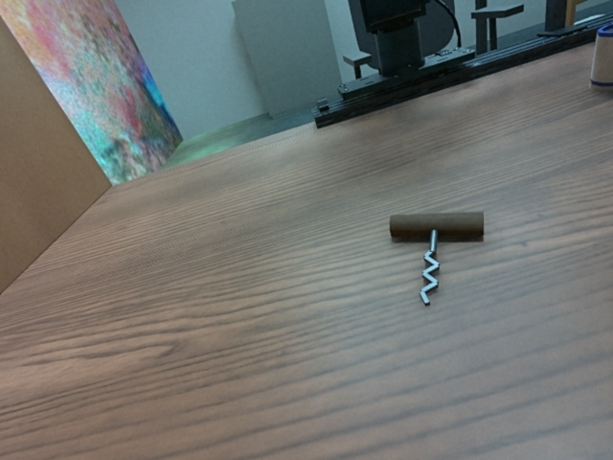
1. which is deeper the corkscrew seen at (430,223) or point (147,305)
point (147,305)
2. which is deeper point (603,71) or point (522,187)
point (603,71)
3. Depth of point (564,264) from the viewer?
~187 mm
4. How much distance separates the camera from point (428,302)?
~189 mm
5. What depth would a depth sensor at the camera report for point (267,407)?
~168 mm
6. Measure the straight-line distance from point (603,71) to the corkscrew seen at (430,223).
~288 mm
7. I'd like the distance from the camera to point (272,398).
~172 mm
